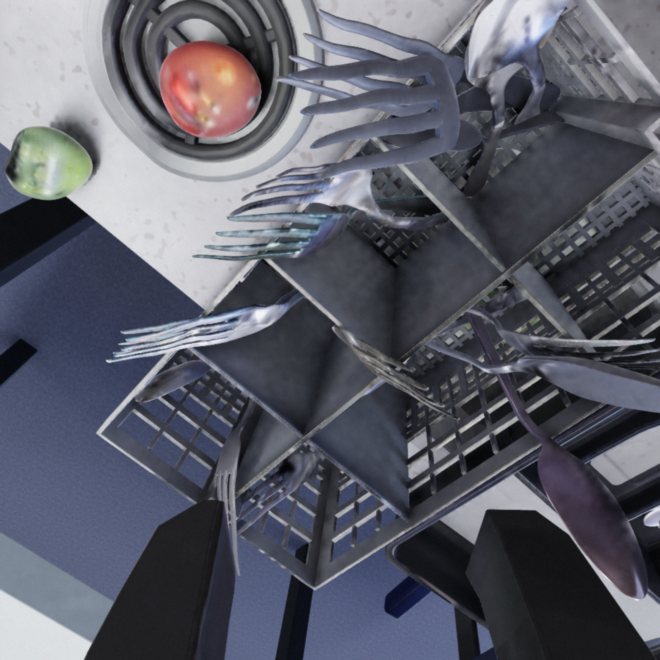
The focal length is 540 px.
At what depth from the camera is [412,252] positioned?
31.2cm

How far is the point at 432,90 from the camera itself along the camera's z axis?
0.150 meters

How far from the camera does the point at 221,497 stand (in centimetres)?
26.7

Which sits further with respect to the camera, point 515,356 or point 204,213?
point 204,213

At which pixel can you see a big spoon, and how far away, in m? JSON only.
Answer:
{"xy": [571, 479], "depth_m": 0.198}

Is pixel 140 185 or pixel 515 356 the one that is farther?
pixel 140 185

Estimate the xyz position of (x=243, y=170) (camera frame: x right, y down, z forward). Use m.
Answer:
(-0.047, -0.087, 0.296)

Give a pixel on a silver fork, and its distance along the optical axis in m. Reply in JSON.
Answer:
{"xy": [251, 323], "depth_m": 0.229}

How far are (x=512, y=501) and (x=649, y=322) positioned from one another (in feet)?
0.722

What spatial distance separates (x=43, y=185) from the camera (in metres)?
0.287

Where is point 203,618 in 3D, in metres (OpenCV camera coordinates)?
(-0.020, 0.046, 0.086)

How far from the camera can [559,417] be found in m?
0.229

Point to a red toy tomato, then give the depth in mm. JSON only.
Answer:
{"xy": [209, 98], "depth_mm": 235}

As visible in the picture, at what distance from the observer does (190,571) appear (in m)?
0.092

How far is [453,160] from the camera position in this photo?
0.285 meters

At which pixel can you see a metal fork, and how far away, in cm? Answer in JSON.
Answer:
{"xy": [443, 92], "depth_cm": 15.3}

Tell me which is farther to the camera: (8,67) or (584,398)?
(8,67)

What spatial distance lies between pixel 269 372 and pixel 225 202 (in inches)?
4.57

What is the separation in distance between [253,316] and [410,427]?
0.451ft

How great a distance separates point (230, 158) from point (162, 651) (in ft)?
0.846

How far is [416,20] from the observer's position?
260mm
